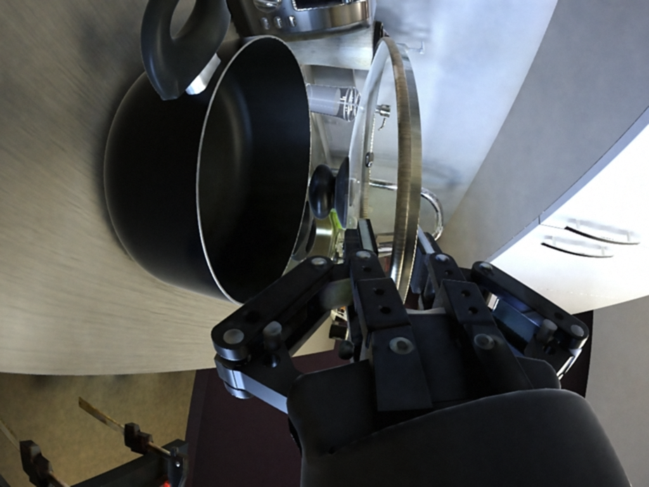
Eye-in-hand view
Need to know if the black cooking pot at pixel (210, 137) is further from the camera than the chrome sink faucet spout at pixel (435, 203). Nope
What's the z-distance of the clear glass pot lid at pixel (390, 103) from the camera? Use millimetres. 146 mm
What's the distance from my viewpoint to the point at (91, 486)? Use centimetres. 23.7 cm
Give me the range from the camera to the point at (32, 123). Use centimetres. 12.7 cm
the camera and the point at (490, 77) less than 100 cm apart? Yep
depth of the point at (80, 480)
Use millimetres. 892 mm
